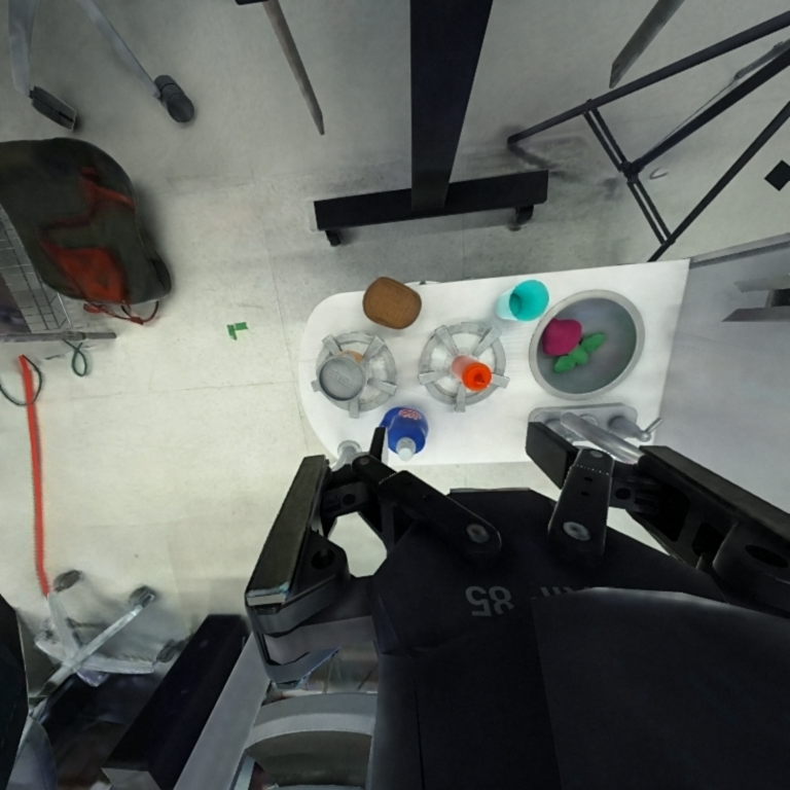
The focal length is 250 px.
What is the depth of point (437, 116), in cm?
35.7
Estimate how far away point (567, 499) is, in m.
0.075
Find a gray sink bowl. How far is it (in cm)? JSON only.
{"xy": [617, 317], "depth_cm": 37.7}
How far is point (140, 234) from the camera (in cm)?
72.8
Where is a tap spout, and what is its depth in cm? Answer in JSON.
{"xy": [601, 437], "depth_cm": 26.3}
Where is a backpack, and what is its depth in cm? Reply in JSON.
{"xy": [68, 234], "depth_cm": 67.8}
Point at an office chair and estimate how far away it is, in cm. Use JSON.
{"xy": [19, 57], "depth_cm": 60.0}
